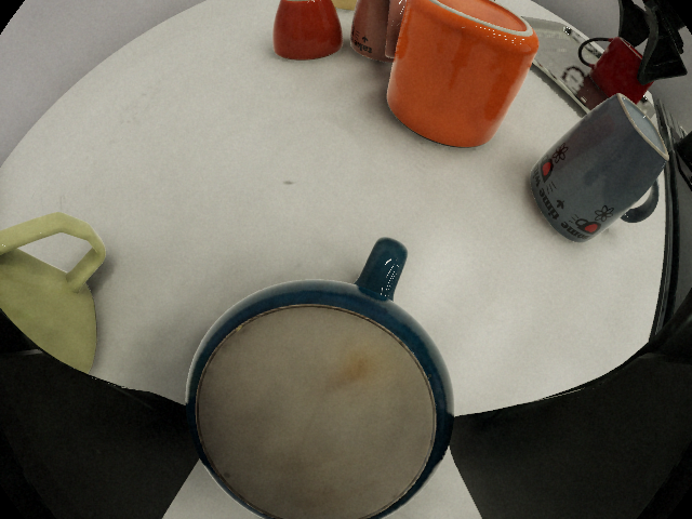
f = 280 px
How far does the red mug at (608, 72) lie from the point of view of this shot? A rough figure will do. 21 centimeters
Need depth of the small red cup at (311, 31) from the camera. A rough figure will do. 18 centimeters
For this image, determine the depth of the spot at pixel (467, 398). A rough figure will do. 12 centimeters
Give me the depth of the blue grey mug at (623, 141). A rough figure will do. 9 centimeters
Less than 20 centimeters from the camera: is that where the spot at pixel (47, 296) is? Yes
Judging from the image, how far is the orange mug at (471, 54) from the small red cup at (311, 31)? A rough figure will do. 14 centimeters
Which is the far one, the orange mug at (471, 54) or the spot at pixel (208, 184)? The spot at pixel (208, 184)
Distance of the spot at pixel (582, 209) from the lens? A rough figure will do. 13 centimeters
